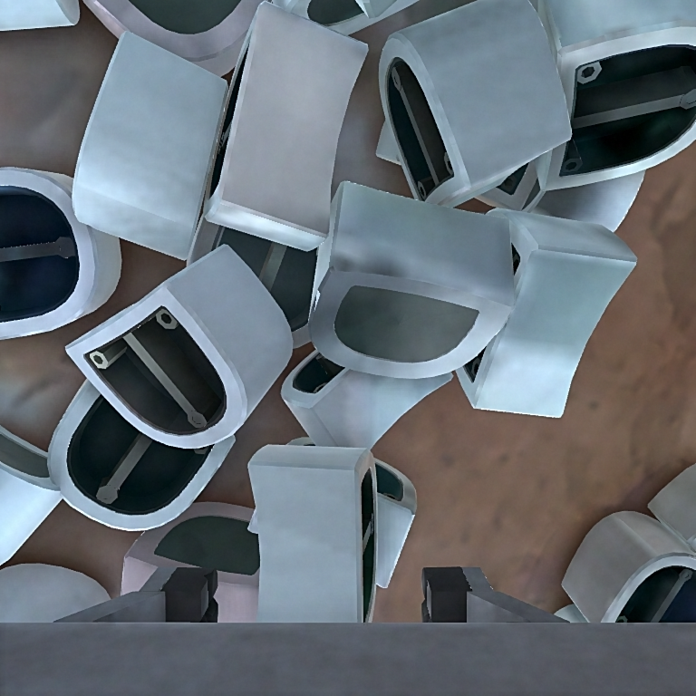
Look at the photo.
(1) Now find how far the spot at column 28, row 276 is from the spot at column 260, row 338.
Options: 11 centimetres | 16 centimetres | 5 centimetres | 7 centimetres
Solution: 7 centimetres
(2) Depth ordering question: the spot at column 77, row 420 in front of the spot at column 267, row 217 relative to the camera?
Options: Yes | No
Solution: No
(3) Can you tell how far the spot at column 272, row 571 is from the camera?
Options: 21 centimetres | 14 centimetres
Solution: 14 centimetres
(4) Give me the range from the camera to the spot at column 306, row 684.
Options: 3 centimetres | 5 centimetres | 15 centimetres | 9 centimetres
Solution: 9 centimetres
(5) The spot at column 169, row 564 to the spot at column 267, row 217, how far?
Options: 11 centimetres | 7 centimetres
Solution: 11 centimetres
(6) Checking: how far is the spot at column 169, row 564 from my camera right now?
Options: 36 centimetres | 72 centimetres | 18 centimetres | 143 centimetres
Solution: 18 centimetres
